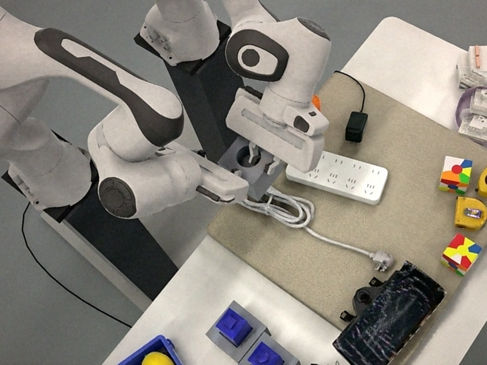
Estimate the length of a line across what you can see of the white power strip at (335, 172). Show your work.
True size ~ 8.6 cm
Opposite edges: (330, 192), (341, 156)
Size in the image = sqrt((341 - 330)**2 + (192 - 156)**2) = 38 px
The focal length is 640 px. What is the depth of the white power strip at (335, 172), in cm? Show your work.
Distance = focal length * true size / size in the image = 640 * 8.6 / 38 = 144.8 cm
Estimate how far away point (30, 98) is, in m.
1.27
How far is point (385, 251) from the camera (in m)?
1.33
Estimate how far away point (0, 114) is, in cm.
123.1
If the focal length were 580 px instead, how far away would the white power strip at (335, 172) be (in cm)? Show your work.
Distance = focal length * true size / size in the image = 580 * 8.6 / 38 = 131.3 cm
